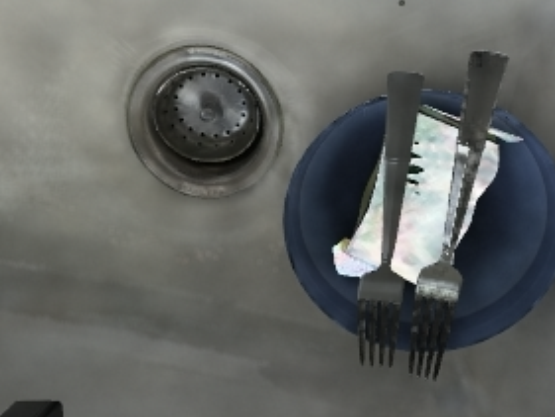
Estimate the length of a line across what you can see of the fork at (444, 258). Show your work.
Physical size ≈ 20.6 cm
Edge pixels: (417, 377), (492, 51)
Size in the image = √((492 - 417)² + (377 - 51)²) = 335 px
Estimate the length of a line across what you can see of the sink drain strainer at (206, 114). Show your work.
Physical size ≈ 7.8 cm
Edge pixels: (170, 78), (242, 150)
Size in the image = √((242 - 170)² + (150 - 78)²) = 102 px
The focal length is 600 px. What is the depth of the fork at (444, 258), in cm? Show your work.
Distance = focal length × physical size / size in the image = 600 × 20.6 / 335 = 36.9 cm
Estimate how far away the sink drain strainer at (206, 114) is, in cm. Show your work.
Distance = focal length × physical size / size in the image = 600 × 7.8 / 102 = 45.9 cm
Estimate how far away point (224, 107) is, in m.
0.466
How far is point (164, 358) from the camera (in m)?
0.454
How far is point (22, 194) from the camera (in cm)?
45.2
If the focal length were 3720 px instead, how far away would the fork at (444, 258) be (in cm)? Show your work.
Distance = focal length × physical size / size in the image = 3720 × 20.6 / 335 = 228.8 cm
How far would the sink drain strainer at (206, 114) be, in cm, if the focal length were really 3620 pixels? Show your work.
Distance = focal length × physical size / size in the image = 3620 × 7.8 / 102 = 276.8 cm
